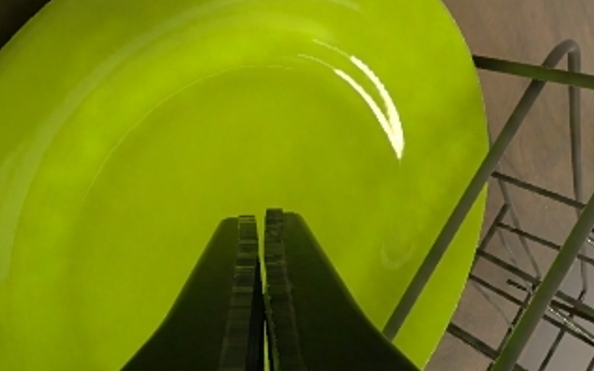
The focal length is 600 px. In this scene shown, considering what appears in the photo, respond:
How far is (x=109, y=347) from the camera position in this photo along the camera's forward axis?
5.35 inches

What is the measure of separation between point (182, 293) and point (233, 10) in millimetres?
67

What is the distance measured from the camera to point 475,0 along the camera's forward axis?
233 mm

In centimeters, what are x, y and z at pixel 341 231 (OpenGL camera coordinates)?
(1.2, -1.3, -17.0)

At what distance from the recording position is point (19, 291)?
0.111 m

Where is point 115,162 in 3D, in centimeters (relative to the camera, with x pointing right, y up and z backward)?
(-3.8, 0.5, -12.3)

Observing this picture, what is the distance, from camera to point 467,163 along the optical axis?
17.4cm

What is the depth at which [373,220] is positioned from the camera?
176mm

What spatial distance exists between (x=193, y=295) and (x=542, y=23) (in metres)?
0.287

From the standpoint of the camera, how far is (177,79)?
0.123 meters

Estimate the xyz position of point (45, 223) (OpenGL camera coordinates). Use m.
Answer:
(-0.048, -0.007, -0.112)

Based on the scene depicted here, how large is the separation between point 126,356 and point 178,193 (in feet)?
0.131

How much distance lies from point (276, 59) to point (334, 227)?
0.174ft

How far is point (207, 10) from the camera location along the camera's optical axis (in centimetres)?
11.4

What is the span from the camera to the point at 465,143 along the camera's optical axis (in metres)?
0.171

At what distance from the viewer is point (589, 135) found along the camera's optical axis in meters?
0.508
